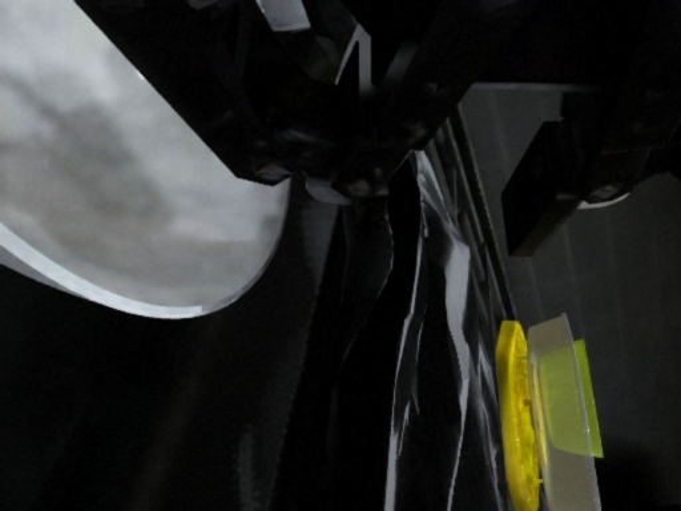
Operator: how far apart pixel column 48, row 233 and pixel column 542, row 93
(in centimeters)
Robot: 54.2
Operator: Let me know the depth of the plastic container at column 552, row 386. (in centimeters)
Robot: 47.4
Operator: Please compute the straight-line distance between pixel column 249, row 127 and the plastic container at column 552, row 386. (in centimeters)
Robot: 43.5
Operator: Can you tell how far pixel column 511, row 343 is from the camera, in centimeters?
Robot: 56.7
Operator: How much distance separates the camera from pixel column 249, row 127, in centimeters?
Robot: 10.5
